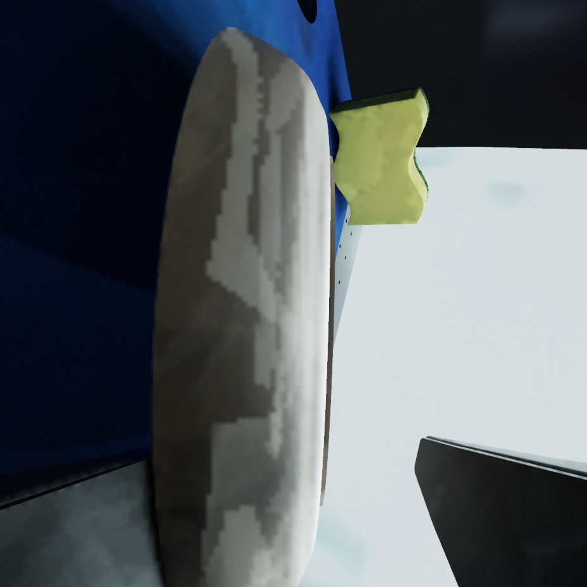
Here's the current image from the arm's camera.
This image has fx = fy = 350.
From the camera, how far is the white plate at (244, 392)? 0.055 metres
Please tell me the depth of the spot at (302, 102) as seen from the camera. 0.080 metres
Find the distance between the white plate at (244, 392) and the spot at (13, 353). 0.078 metres
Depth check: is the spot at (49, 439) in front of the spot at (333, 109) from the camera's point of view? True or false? true
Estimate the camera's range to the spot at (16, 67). 0.087 metres
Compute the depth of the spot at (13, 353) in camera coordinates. 0.094 metres
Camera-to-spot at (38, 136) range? 0.093 metres
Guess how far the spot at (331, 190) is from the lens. 0.097 metres
